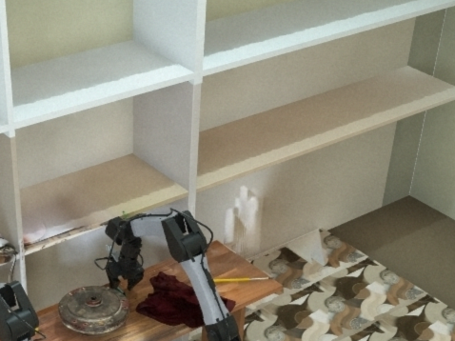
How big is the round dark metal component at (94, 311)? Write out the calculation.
True size ~ 21.1 cm
Edges: (58, 311), (129, 311)
Size in pixels = 129 - 58 = 71 px
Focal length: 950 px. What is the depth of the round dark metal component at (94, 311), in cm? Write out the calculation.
Depth = focal length * true size / size in pixels = 950 * 21.1 / 71 = 282.3 cm
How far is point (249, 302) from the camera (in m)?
3.03
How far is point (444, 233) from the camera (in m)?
4.33
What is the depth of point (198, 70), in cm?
289.2
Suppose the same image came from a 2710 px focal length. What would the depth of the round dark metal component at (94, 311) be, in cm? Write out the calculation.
Depth = focal length * true size / size in pixels = 2710 * 21.1 / 71 = 805.4 cm
